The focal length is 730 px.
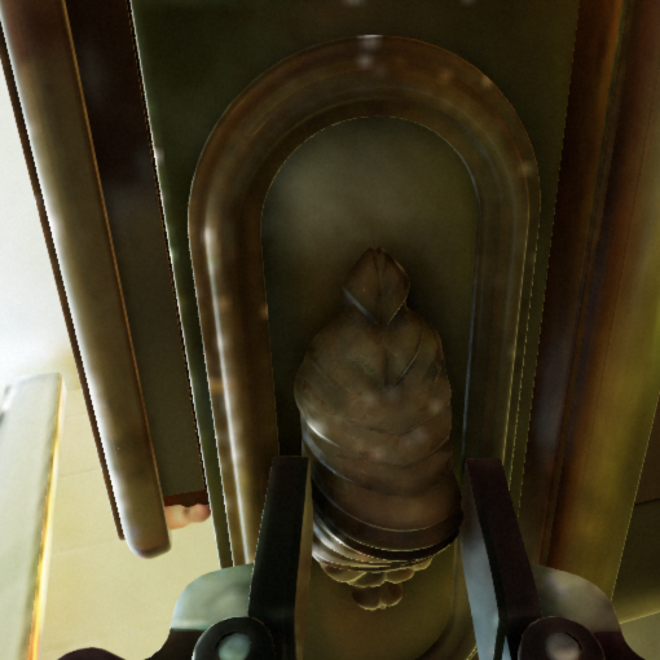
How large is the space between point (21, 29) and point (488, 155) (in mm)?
130

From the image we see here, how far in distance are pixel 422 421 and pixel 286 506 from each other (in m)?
0.030

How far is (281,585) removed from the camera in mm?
113

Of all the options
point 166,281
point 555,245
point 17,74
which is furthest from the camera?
point 166,281

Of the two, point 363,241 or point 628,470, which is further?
point 628,470

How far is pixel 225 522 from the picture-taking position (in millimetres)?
154

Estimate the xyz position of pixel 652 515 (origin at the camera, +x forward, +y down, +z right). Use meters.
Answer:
(0.208, 0.054, 0.094)

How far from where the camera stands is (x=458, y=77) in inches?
4.73

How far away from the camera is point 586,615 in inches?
4.34

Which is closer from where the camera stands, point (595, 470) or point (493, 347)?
point (493, 347)

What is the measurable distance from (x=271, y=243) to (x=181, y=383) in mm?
141

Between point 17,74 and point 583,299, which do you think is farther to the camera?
point 17,74

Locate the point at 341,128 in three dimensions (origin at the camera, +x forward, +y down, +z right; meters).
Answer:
(0.122, -0.033, 0.002)

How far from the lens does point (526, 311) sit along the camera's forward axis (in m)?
0.144

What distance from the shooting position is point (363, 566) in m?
0.149

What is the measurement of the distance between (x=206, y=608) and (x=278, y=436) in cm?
4.2

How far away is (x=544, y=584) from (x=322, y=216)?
0.234 feet

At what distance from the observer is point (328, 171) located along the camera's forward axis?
12.5 centimetres

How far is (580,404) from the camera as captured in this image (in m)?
0.171

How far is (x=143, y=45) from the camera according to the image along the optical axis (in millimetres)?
110

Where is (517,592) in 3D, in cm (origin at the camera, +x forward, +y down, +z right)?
(11.1, 4.0, 2.9)

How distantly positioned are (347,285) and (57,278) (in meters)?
0.127

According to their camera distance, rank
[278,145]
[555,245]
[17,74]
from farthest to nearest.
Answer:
1. [17,74]
2. [555,245]
3. [278,145]
